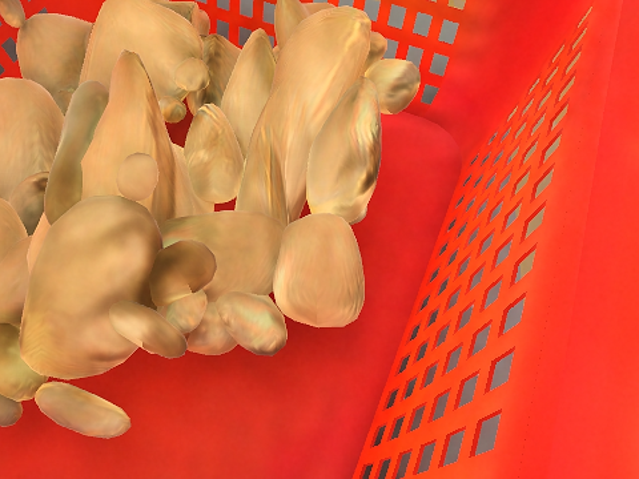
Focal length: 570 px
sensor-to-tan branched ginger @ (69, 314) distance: 132 millimetres
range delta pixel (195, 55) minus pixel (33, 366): 57 millimetres
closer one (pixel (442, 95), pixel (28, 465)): pixel (28, 465)
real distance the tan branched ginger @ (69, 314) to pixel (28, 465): 51 millimetres
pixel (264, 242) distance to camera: 151 millimetres
